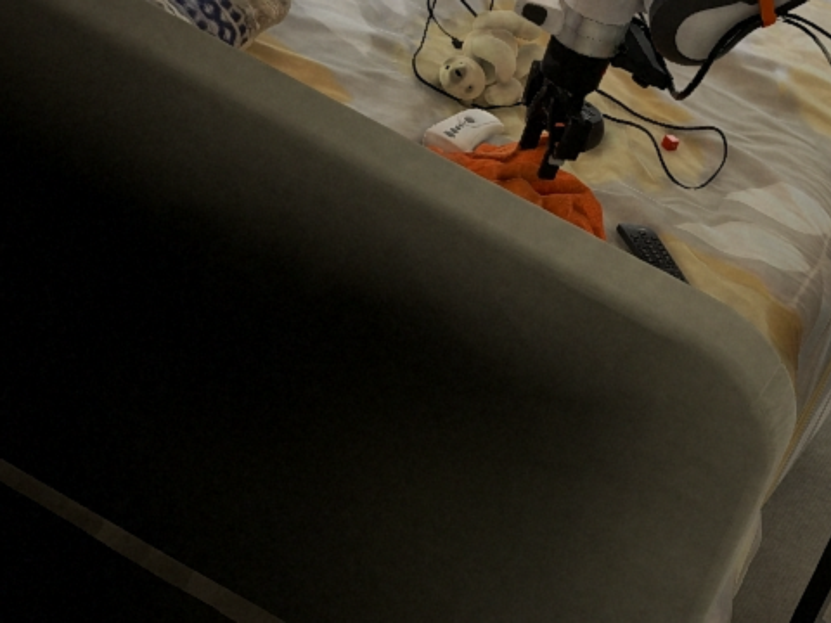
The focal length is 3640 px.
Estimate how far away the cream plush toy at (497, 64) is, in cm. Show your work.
Actual span ≈ 9.4 cm
Edge pixels: (464, 40), (519, 80)
Span in the image = √((519 − 464)² + (80 − 40)²) = 68 px
Depth = focal length × actual span ÷ span in the image = 3640 × 9.4 ÷ 68 = 503.2 cm
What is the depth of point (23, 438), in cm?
376.4
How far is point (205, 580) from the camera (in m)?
3.764
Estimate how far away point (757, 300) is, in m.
4.604
